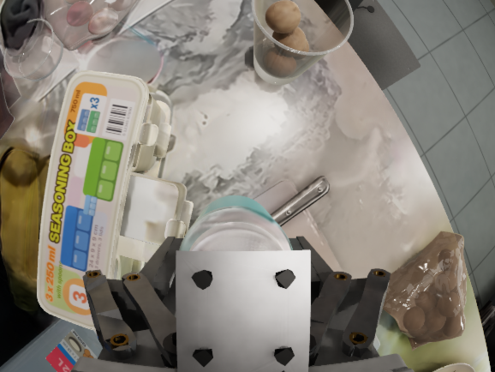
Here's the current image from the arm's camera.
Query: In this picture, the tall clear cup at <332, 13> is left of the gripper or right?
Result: right
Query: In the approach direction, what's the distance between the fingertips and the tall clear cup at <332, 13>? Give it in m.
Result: 0.082 metres
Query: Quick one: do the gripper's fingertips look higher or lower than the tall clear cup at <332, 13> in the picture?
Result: lower
